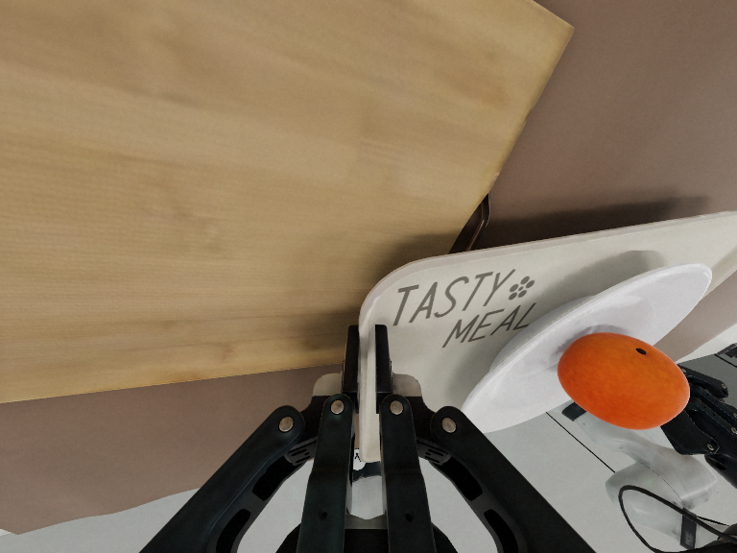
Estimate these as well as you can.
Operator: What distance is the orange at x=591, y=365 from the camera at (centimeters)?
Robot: 20 centimeters
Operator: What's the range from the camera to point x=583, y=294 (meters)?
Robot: 0.19 meters
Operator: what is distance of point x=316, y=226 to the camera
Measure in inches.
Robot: 5 inches
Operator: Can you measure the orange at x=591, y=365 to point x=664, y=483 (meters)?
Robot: 0.86 meters
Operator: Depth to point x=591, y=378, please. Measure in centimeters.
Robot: 19 centimeters
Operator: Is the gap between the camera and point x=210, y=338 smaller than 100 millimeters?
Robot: no
